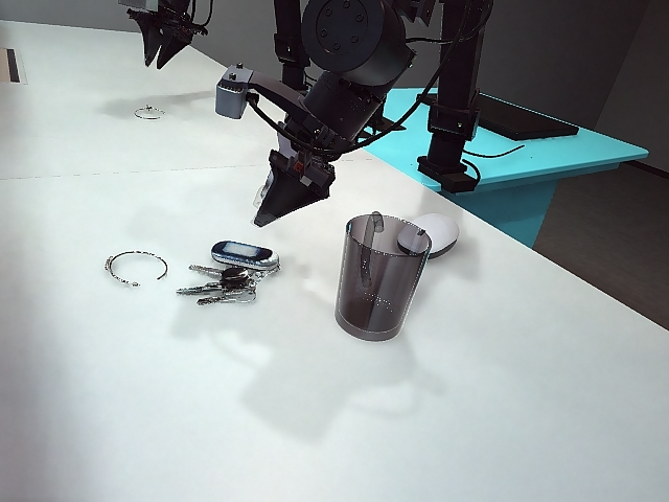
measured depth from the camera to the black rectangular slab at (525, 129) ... 1.166 meters
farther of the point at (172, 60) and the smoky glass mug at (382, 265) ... the point at (172, 60)
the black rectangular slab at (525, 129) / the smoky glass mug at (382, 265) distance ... 0.963 meters
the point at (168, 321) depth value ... 0.398 meters
